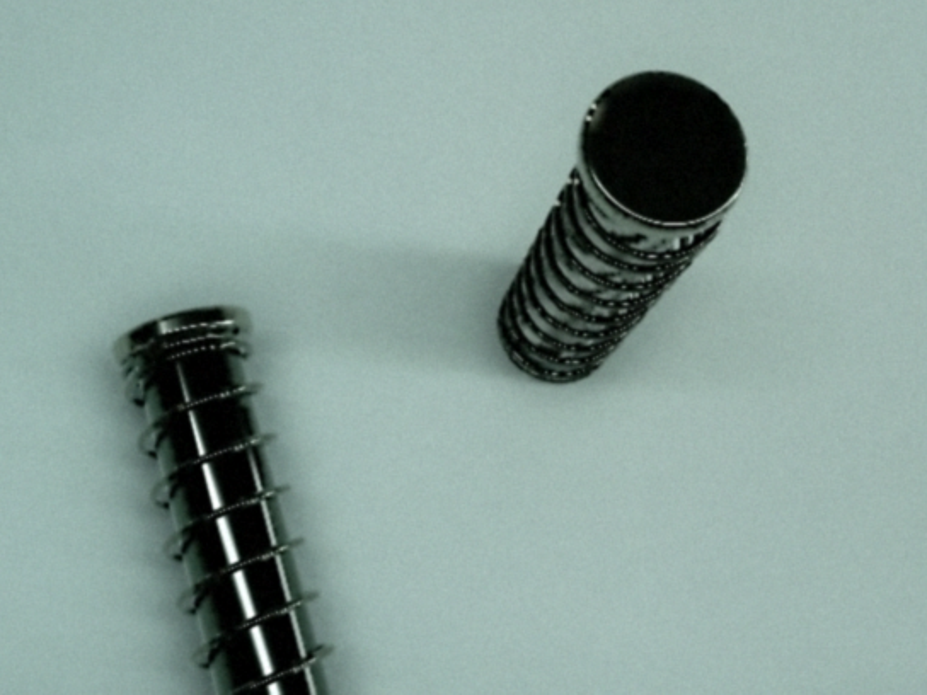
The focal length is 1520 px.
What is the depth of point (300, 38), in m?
0.20
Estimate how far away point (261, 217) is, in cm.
19.3
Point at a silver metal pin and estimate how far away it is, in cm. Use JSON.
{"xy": [684, 138], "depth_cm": 14.2}
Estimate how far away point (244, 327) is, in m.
0.17
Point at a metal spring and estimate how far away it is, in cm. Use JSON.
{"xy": [126, 384], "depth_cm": 17.0}
